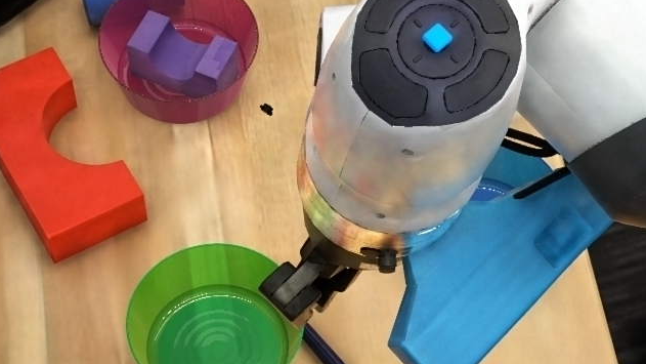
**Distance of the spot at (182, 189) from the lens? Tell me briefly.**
It's 47.0 inches away.

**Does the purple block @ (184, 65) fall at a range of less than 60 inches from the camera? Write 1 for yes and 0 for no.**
1

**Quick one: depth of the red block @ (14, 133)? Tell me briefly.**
It's about 46.2 inches away.

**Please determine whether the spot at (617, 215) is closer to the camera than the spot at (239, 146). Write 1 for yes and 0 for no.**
1

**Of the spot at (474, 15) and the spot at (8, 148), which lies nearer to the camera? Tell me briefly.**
Pretty sure it's the spot at (474, 15).

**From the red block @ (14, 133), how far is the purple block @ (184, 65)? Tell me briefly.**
It's about 5.5 inches.

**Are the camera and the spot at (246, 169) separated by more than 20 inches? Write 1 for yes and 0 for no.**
1

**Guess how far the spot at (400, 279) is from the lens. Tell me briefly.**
I'd say 45.6 inches.

